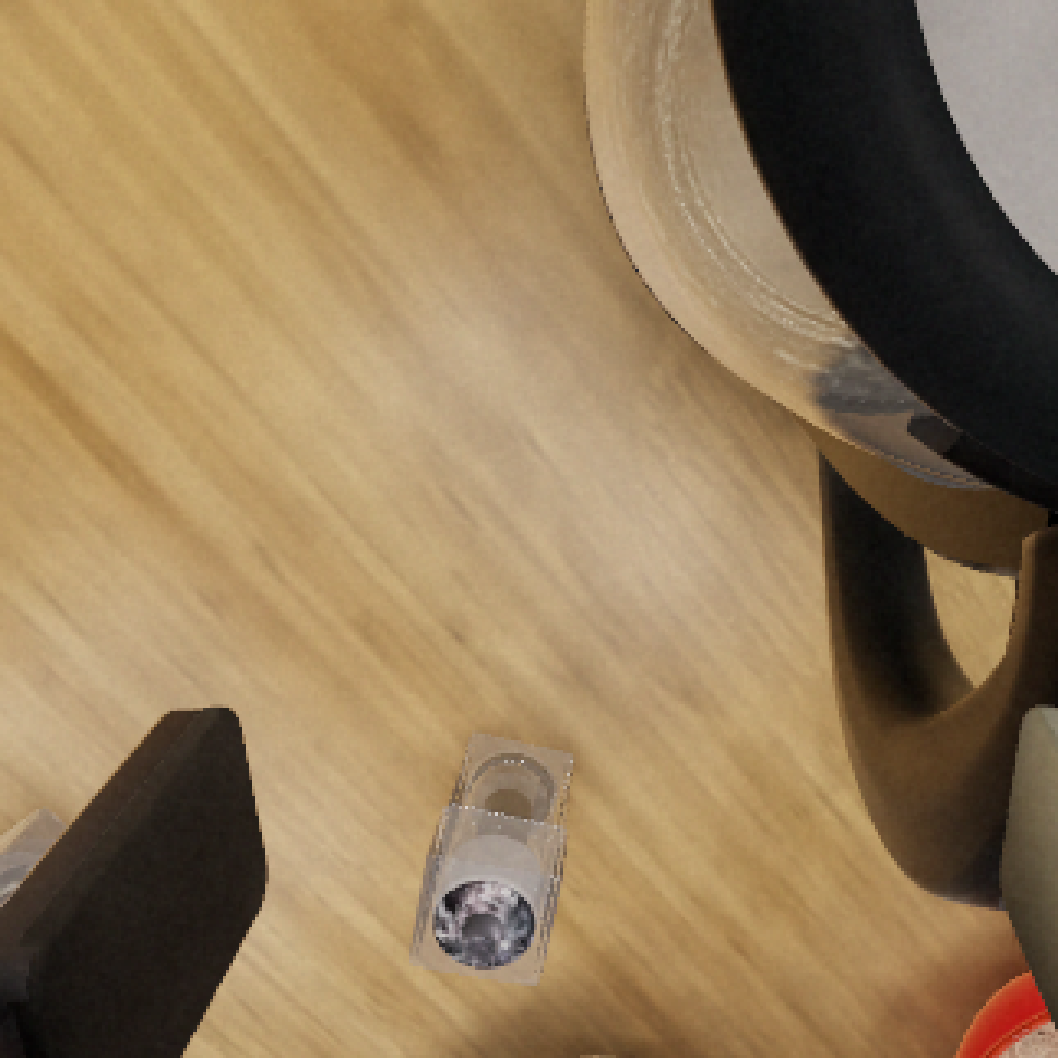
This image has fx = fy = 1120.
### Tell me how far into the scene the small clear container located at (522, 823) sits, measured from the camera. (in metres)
0.325 metres.

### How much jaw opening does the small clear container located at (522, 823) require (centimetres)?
3.7 centimetres.

